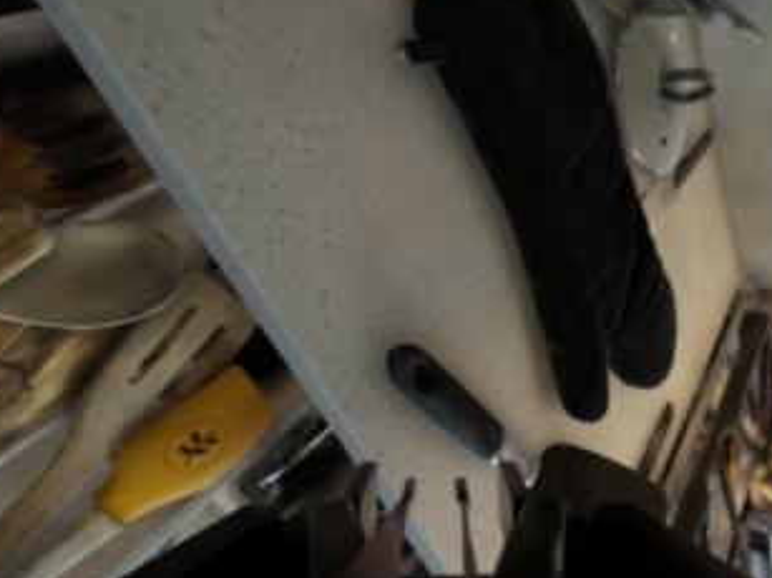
Q: What's the approach-axis offset to the black oven mitts at 599,280 from the fingertips? Give it in centimetres.
A: 15.3 centimetres
Q: Along the line the hand is pointing, how far ahead of the fingertips does the slotted wooden utensil at 101,425 lie? Give it in centimetres.
A: 7.8 centimetres
Q: Tool tip moves 22 centimetres along its heading. Still short of the yellow spatula at 217,423 afterwards? Return a boolean.
A: false
Q: The yellow spatula at 217,423 is to the right of the end effector, true? Return a boolean.
A: false
Q: Test item: indicate whether the slotted wooden utensil at 101,425 is located left or right of the gripper.
A: left
